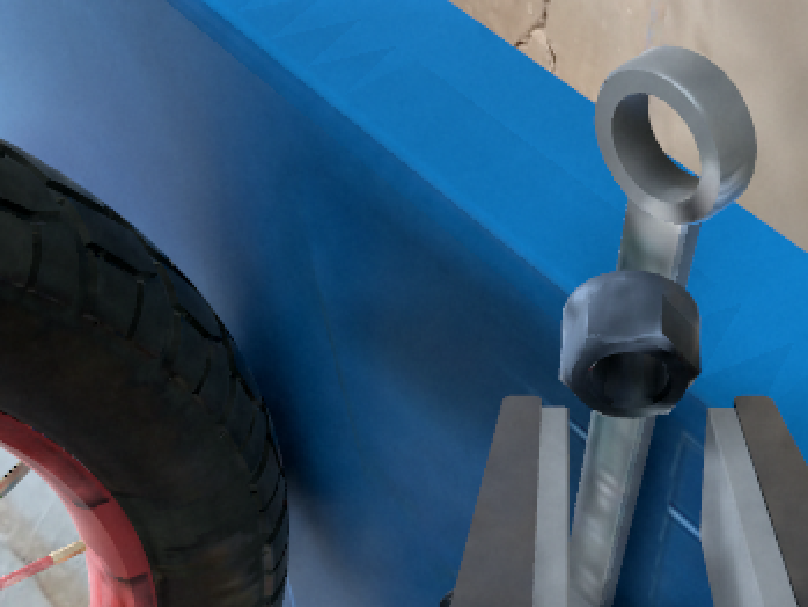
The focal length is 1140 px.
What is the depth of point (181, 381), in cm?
29.1
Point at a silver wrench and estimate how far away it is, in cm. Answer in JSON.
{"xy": [723, 151], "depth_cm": 14.1}
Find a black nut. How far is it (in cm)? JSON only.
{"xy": [649, 334], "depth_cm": 11.5}
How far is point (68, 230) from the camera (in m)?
0.251
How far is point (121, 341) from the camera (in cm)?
27.0
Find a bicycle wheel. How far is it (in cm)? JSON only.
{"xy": [151, 471], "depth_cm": 30.6}
